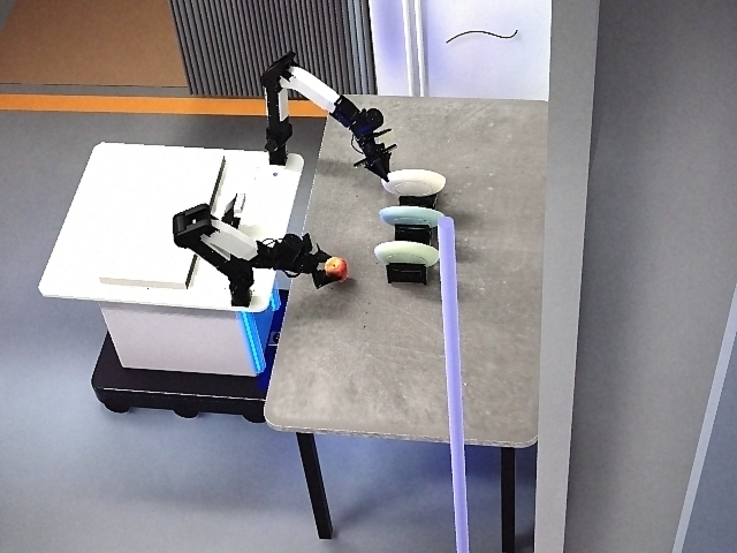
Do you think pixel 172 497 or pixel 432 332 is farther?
pixel 172 497

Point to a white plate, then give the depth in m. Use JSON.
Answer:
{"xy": [409, 179], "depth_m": 3.889}

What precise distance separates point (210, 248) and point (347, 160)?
0.760m

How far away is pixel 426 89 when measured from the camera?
527.2 cm

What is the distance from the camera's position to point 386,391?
11.882 ft

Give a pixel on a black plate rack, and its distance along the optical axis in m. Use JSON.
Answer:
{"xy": [409, 274], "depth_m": 3.847}

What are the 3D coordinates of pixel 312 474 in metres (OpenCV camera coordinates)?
(-0.168, 0.593, 3.880)

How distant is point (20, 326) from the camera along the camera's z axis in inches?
191.99

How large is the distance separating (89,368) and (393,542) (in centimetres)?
134.2

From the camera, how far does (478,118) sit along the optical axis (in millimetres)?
4322

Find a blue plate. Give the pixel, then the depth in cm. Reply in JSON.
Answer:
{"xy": [402, 214], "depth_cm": 383.6}

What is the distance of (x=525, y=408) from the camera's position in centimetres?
354.5

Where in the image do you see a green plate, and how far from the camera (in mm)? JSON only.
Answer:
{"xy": [399, 255], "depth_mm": 3765}

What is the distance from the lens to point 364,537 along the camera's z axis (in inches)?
164.27

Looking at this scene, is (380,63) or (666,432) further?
(380,63)

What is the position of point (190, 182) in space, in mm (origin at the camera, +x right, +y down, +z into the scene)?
(-574, -303, 4170)

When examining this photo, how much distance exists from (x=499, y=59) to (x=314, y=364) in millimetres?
1910

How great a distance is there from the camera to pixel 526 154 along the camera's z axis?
4.189m

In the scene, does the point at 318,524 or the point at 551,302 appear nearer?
the point at 551,302

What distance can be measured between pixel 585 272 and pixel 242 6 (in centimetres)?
348.0

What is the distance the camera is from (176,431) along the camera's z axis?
14.777 ft
